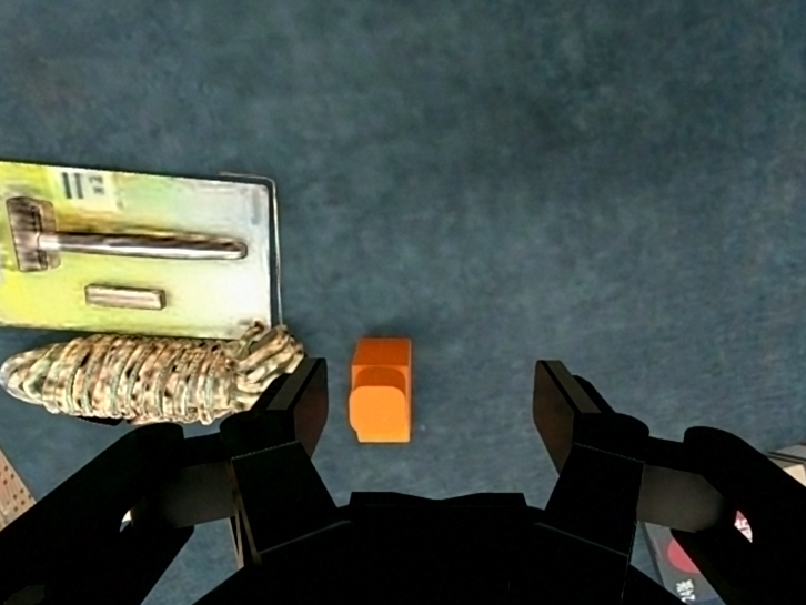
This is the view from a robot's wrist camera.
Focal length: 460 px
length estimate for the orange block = 6.4 cm
